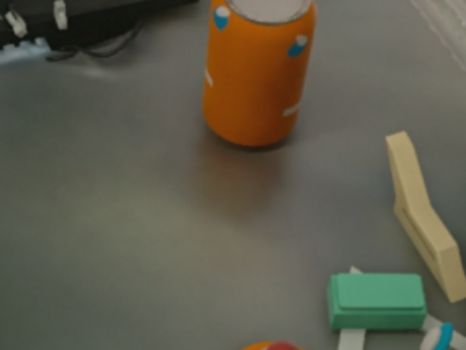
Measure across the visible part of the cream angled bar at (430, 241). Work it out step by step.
Physical size: about 11.2 cm
Edge pixels: (385, 138), (457, 300)
Size in pixels = sqrt((457 - 385)^2 + (300 - 138)^2) = 177 px
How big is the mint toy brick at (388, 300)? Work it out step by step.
Physical size: about 5.8 cm
Edge pixels: (327, 300), (425, 300)
Size in pixels = 425 - 327 = 98 px
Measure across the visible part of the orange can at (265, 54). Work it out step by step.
Physical size: about 6.3 cm
Edge pixels: (207, 49), (308, 58)
Size in pixels = sqrt((308 - 207)^2 + (58 - 49)^2) = 101 px
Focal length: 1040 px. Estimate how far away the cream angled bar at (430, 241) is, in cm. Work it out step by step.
Depth = focal length * physical size / size in pixels = 1040 * 11.2 / 177 = 65.8 cm
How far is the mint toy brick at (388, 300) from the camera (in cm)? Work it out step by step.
Depth = focal length * physical size / size in pixels = 1040 * 5.8 / 98 = 61.6 cm
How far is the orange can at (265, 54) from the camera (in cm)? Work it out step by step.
Depth = focal length * physical size / size in pixels = 1040 * 6.3 / 101 = 64.9 cm
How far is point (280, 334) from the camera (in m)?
0.618
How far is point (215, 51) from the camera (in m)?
0.649
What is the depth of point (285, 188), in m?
0.688
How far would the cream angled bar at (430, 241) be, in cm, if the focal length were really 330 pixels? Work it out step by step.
Depth = focal length * physical size / size in pixels = 330 * 11.2 / 177 = 20.9 cm
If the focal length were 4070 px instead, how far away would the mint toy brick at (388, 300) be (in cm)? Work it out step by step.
Depth = focal length * physical size / size in pixels = 4070 * 5.8 / 98 = 240.9 cm
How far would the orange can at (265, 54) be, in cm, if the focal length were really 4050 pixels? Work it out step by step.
Depth = focal length * physical size / size in pixels = 4050 * 6.3 / 101 = 252.6 cm
